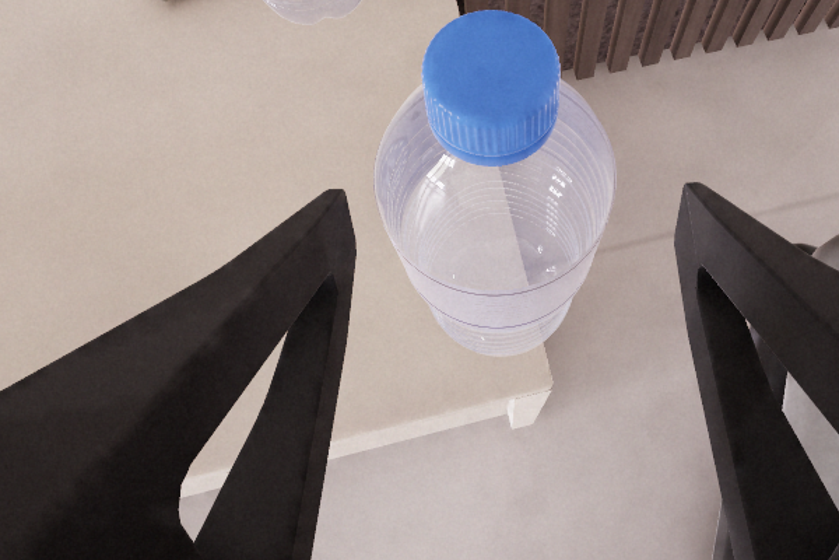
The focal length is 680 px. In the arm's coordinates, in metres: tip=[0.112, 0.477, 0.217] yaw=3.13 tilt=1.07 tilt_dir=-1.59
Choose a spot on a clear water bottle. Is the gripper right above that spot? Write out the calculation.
Clear water bottle: pixel (536, 228)
Where the gripper would land: (511, 368)
Error right in the image ≈ 0.006 m
Error up in the image ≈ 0.011 m
Image right, in the arm's axes = (cos(yaw), sin(yaw)) = (cos(3.13), sin(3.13)) = (-1.000, 0.012)
Image up, in the arm's axes = (-sin(yaw), cos(yaw)) = (-0.012, -1.000)
Move = error right * image right + error up * image up = 0.006 * (-1.000, 0.012) + 0.011 * (-0.012, -1.000) = (-0.006, -0.011) m
Goal = tip + move = (0.112, 0.477) + (-0.006, -0.011) = (0.106, 0.466) m
Length of the move = sqrt((-0.006)^2 + (-0.011)^2) = 0.013 m
Lined up (within 0.02 m)? 0.013 < 0.02, so yes
